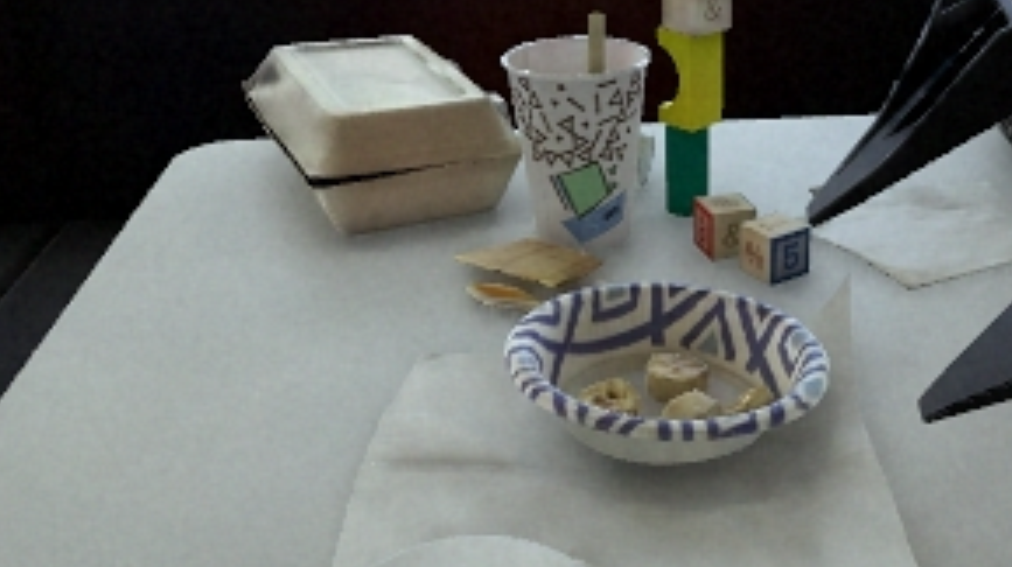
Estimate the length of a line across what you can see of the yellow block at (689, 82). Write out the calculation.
Physical size: about 5.8 cm
Edge pixels: (689, 35), (689, 129)
Apparent size = 129 - 35 = 94 px
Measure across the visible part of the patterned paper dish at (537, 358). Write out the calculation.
Physical size: about 14.7 cm
Edge pixels: (508, 374), (829, 374)
Apparent size = 829 - 508 = 321 px
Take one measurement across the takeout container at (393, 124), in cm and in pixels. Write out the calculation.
Physical size: about 14.9 cm
Edge pixels: (280, 147), (507, 109)
Apparent size = sqrt((507 - 280)^2 + (147 - 109)^2) = 230 px
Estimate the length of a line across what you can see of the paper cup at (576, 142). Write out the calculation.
Physical size: about 7.1 cm
Edge pixels: (518, 137), (636, 148)
Apparent size = sqrt((636 - 518)^2 + (148 - 137)^2) = 119 px
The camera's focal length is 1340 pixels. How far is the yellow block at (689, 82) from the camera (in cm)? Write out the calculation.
Depth = focal length * physical size / apparent size = 1340 * 5.8 / 94 = 82.7 cm
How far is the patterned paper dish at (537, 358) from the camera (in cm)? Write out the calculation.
Depth = focal length * physical size / apparent size = 1340 * 14.7 / 321 = 61.4 cm
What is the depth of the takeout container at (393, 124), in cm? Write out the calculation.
Depth = focal length * physical size / apparent size = 1340 * 14.9 / 230 = 86.8 cm
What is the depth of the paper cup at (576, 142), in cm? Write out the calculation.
Depth = focal length * physical size / apparent size = 1340 * 7.1 / 119 = 79.9 cm
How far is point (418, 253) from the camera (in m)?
0.834
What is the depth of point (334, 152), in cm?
81.9
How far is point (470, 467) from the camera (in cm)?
60.7
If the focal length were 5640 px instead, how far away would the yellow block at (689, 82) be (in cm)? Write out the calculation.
Depth = focal length * physical size / apparent size = 5640 * 5.8 / 94 = 348.0 cm
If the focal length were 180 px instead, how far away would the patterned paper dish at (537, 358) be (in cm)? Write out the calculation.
Depth = focal length * physical size / apparent size = 180 * 14.7 / 321 = 8.2 cm
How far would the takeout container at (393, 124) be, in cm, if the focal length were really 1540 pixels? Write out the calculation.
Depth = focal length * physical size / apparent size = 1540 * 14.9 / 230 = 99.8 cm
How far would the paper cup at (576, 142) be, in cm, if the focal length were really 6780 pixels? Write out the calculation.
Depth = focal length * physical size / apparent size = 6780 * 7.1 / 119 = 404.5 cm
